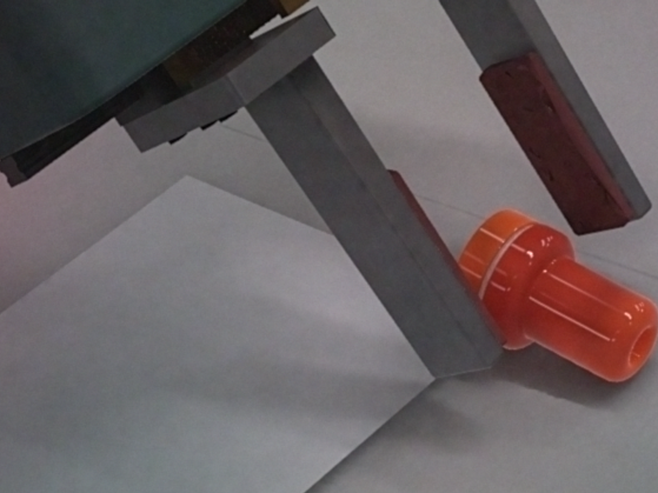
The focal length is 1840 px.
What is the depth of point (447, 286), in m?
0.34
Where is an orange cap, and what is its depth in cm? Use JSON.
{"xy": [483, 238], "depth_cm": 36.3}
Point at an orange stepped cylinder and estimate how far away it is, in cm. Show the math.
Location: (565, 298)
Edges: (494, 260), (637, 370)
Span in the image = sqrt((637 - 494)^2 + (370 - 260)^2) = 180 px
Physical span ≈ 3.5 cm
Distance = focal length * physical span / span in the image = 1840 * 3.5 / 180 = 35.8 cm
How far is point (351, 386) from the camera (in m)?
0.37
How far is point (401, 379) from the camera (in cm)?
37.2
